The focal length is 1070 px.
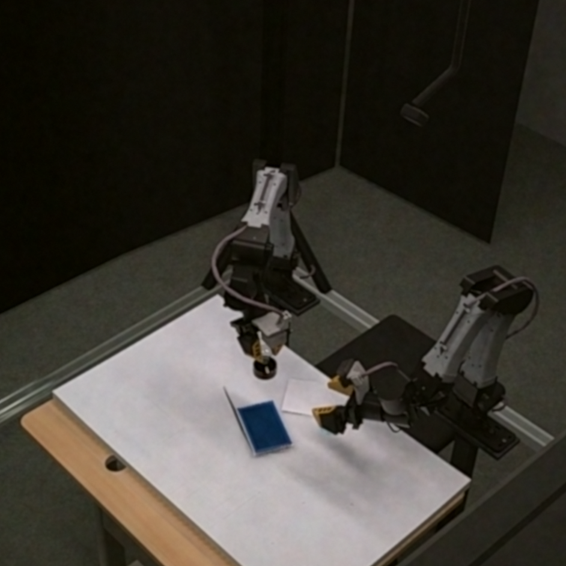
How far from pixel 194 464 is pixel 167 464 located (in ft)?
0.19

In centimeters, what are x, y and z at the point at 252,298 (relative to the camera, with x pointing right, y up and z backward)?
(-6.1, -3.1, -214.4)

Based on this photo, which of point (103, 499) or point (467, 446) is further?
point (467, 446)

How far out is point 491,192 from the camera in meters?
3.90

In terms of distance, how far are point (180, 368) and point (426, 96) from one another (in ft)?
2.78

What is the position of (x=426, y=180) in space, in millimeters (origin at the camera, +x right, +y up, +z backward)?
(551, 394, -4094)

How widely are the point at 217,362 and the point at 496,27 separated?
1.71 metres

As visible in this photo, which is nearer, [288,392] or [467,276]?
[467,276]

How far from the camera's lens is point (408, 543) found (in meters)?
2.14

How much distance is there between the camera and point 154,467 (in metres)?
2.23

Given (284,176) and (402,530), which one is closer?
(402,530)

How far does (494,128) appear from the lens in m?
3.75

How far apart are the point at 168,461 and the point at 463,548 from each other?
1955mm

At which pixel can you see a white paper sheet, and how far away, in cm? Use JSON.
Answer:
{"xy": [306, 399], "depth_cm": 240.1}

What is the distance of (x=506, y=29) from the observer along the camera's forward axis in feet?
11.53

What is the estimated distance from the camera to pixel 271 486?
2.21 metres

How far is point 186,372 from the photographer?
2.45 metres

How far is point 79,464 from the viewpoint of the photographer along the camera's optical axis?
7.401ft
